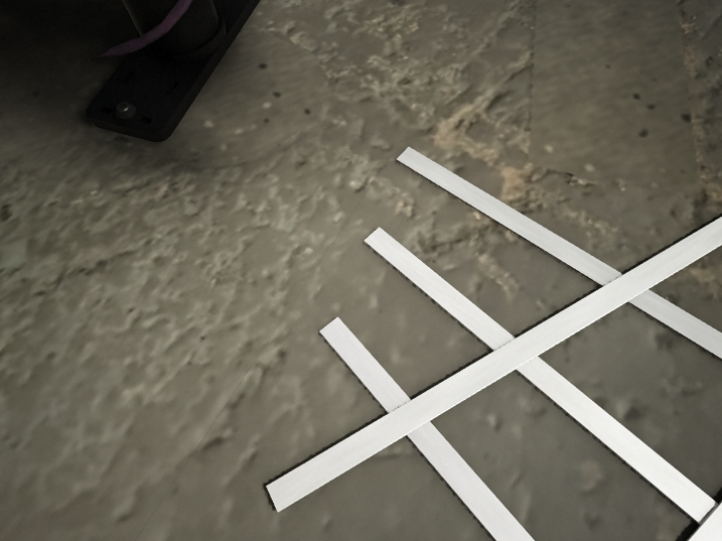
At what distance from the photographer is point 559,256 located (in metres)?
0.314

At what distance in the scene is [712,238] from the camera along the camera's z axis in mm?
311

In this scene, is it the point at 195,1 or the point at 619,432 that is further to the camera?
the point at 195,1

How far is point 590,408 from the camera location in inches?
10.71

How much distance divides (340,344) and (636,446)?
0.163 meters

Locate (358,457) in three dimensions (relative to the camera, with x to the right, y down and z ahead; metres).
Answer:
(-0.001, 0.098, 0.266)

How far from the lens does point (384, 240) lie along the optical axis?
0.327m

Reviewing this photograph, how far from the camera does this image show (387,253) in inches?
12.68

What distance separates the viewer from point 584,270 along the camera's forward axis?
30.9 centimetres

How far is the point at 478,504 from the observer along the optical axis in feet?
0.834

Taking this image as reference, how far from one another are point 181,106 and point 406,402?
27.3cm

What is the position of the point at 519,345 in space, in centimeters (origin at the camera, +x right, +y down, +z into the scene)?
(8.9, 4.2, 28.8)

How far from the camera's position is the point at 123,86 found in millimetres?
394

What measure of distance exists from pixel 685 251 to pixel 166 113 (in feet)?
1.178

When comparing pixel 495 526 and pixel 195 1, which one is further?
pixel 195 1

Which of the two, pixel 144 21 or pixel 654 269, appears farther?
pixel 144 21

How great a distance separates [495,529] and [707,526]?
0.098 metres
